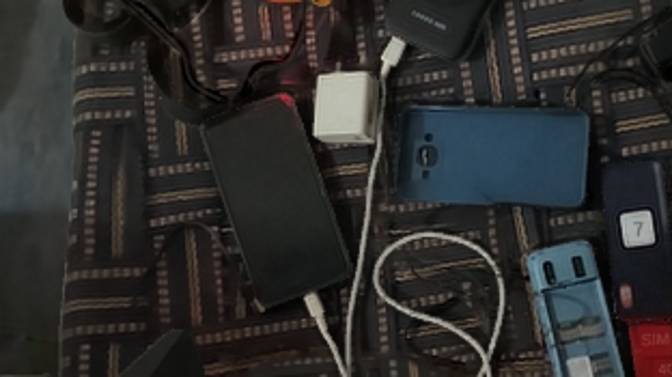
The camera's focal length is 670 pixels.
camera to the black power bank at pixel (431, 1) distance pls
Use a full sentence.
=> The range from the camera to the black power bank at pixel (431, 1) is 51.5 centimeters.
what's the real distance the blue phone case at pixel (431, 160) to the black power bank at pixel (431, 1)
Use a full sentence.
=> The straight-line distance between the blue phone case at pixel (431, 160) and the black power bank at pixel (431, 1) is 12.2 centimeters.
Find the depth of the spot at pixel (158, 300). Use a full sentence.
=> Seen from the camera, the spot at pixel (158, 300) lies at a depth of 54.1 centimeters.
Give me the range from the camera to the blue phone case at pixel (431, 160). Use a full sentence.
=> From where the picture was taken, the blue phone case at pixel (431, 160) is about 51.4 centimeters away.
Where along the depth axis is the black phone at pixel (246, 154), counting from the camera? Use a full sentence.
=> Along the camera's viewing axis, the black phone at pixel (246, 154) is 54.7 centimeters out.
How far does the black phone at pixel (246, 154) sit from the light blue open phone at pixel (546, 274)? Use a full sentence.
=> From the light blue open phone at pixel (546, 274) to the black phone at pixel (246, 154) it is 24.9 centimeters.
